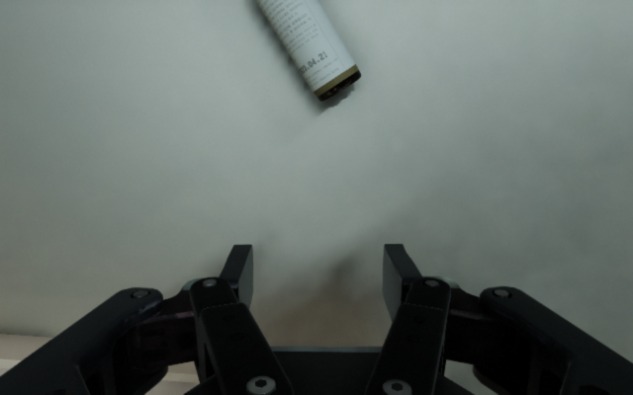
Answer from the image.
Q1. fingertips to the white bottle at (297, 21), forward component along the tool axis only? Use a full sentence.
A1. Along where the gripper points, the separation between its tips and the white bottle at (297, 21) is 0.039 m.

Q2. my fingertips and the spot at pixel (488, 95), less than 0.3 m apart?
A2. yes

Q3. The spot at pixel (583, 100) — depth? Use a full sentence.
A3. Seen from the camera, the spot at pixel (583, 100) lies at a depth of 0.233 m.

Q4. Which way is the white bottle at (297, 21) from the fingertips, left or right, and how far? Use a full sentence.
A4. Compared with the fingertips, the white bottle at (297, 21) sits off to the side by 0.009 m to the left.

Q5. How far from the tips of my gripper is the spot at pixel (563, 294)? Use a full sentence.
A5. Measured from the fingertips, the spot at pixel (563, 294) is 0.155 m away.

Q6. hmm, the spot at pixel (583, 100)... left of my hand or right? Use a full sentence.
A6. In this image, the spot at pixel (583, 100) sits on the gripper's right.

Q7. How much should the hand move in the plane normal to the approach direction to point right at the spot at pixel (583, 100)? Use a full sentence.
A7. To line the gripper up with the spot at pixel (583, 100) in its own frame, it should move 0.134 m to the right and 0.065 m up.

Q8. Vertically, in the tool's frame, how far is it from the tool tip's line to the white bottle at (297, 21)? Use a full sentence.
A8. Measured in the wrist cam image, the white bottle at (297, 21)'s vertical distance from the end effector's aim line is 0.099 m up.

